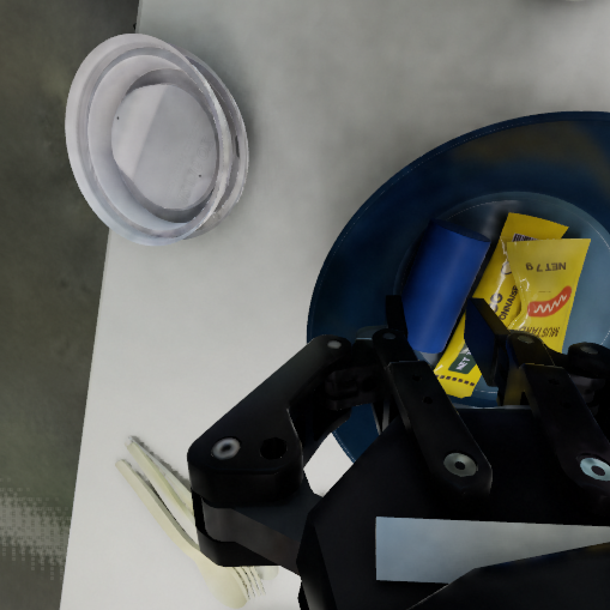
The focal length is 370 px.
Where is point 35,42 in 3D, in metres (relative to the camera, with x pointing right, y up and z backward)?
(-0.762, 0.779, -1.134)

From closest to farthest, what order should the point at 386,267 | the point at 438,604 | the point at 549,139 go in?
the point at 438,604
the point at 549,139
the point at 386,267

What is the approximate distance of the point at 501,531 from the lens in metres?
0.060

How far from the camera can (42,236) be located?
4.620 feet

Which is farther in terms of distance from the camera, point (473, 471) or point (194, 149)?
point (194, 149)

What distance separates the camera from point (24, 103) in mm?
1225

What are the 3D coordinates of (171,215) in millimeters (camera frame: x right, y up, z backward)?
(-67, 51, -206)

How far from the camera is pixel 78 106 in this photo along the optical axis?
191mm

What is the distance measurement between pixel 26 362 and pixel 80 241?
0.611 metres

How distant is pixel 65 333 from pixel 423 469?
1.720 metres

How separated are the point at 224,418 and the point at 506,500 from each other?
0.202 feet

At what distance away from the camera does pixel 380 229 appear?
0.470 feet

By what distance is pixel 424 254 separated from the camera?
0.527ft

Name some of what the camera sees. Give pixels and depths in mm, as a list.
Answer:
- blue cylinder (447, 242): 150 mm
- cup lid (143, 181): 204 mm
- mustard packet (547, 295): 161 mm
- cream plastic fork (146, 464): 302 mm

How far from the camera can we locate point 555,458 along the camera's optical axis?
0.230ft

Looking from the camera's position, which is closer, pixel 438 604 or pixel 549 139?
pixel 438 604

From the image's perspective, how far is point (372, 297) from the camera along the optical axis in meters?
0.178

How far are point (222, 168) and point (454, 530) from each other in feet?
0.519
